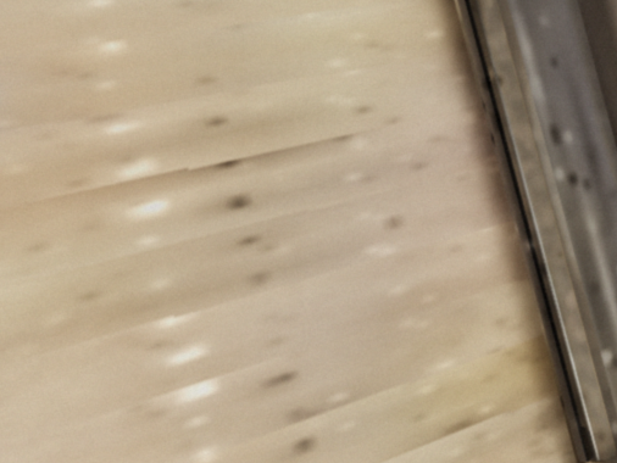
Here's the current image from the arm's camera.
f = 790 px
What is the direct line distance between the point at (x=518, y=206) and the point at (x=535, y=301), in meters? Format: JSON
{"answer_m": 0.053}
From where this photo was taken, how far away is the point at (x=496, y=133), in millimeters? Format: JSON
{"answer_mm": 409}
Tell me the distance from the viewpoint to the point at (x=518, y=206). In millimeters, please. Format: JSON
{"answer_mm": 407}
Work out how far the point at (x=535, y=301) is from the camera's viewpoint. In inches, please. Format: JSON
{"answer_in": 16.6}
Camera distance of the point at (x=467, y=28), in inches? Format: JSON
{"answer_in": 16.2}
